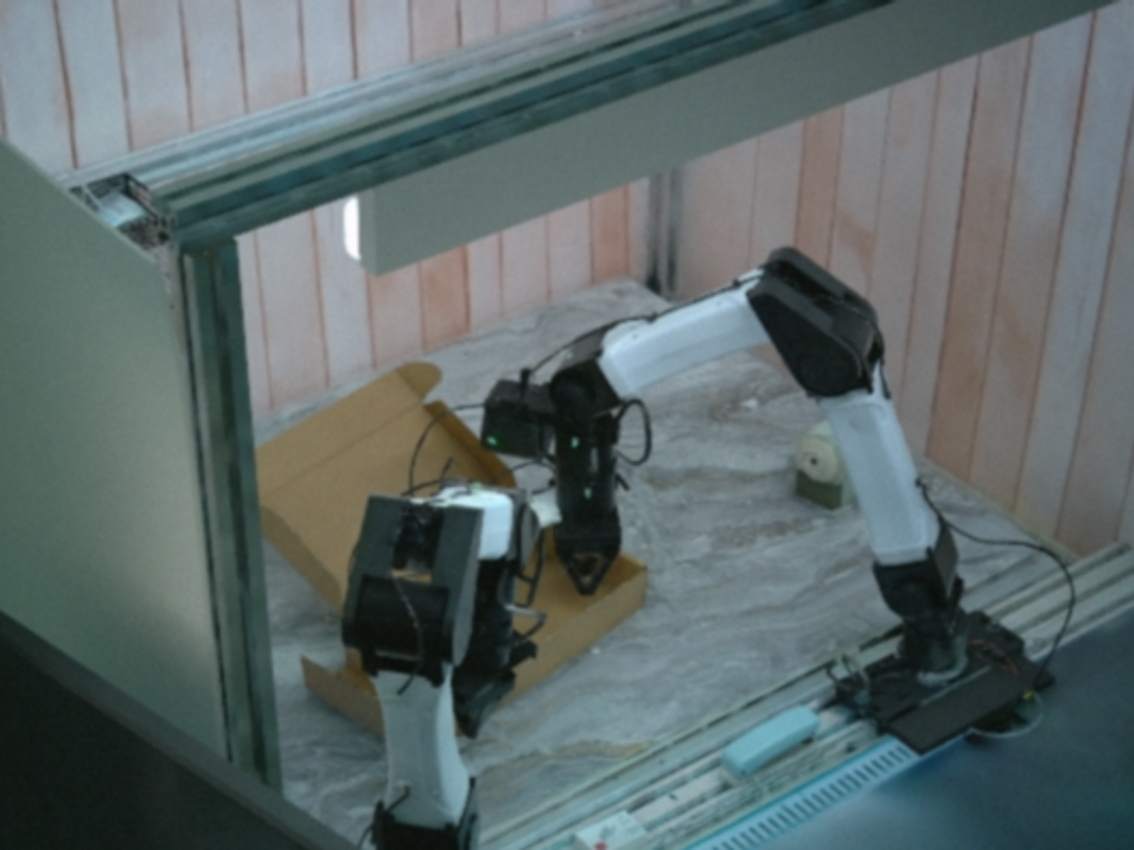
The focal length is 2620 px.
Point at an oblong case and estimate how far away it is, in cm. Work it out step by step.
Pixel: (737, 757)
Edge pixels: (722, 769), (819, 720)
Apparent span = sqrt((819 - 722)^2 + (769 - 720)^2) = 109 px
Physical span ≈ 10.5 cm
Distance from the camera = focal length * physical span / apparent span = 2620 * 10.5 / 109 = 252.4 cm
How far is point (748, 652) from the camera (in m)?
2.617
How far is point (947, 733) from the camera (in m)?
2.496
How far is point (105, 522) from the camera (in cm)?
165.4
